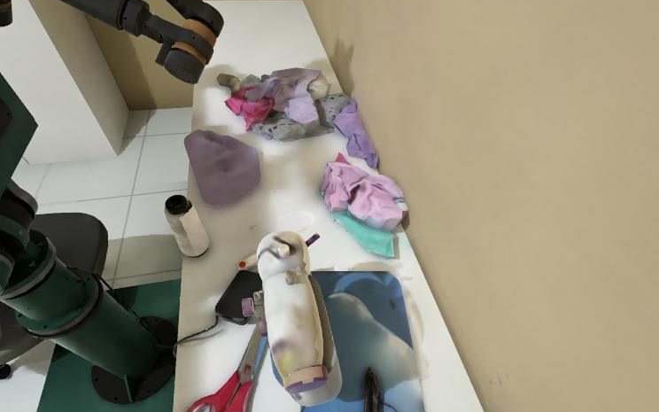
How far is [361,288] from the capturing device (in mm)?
599

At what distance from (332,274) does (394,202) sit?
0.632ft

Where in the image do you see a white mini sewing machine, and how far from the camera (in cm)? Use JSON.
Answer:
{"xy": [284, 258], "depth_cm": 40.0}

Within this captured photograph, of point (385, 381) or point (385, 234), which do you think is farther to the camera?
point (385, 234)

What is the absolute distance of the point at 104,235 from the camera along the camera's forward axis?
1.09 meters

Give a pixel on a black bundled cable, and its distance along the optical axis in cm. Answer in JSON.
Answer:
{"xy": [375, 400], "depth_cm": 47.4}

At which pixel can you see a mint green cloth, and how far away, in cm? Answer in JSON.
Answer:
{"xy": [380, 239], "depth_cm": 65.0}

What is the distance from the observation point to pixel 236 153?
773mm

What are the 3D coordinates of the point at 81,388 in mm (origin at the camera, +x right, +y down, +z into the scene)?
(-716, 528, 939)

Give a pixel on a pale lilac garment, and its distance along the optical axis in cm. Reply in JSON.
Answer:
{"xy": [302, 104], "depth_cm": 84.7}

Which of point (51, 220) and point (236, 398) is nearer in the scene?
point (236, 398)

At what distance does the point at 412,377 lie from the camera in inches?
20.15

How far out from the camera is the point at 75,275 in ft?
2.15

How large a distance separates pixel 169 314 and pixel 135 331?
24.1 cm

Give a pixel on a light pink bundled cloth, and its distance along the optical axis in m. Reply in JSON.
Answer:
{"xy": [356, 193], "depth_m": 0.671}

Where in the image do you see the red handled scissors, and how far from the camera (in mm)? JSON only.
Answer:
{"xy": [217, 403], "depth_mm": 462}

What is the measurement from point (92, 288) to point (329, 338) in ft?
1.88

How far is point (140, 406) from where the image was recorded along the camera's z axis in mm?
924

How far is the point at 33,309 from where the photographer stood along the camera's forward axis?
0.58 meters

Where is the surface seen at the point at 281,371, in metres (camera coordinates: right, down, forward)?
(-0.050, 0.173, 0.342)

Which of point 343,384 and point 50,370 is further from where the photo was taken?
point 50,370

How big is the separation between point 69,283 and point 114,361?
31.4 centimetres

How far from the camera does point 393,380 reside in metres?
0.51
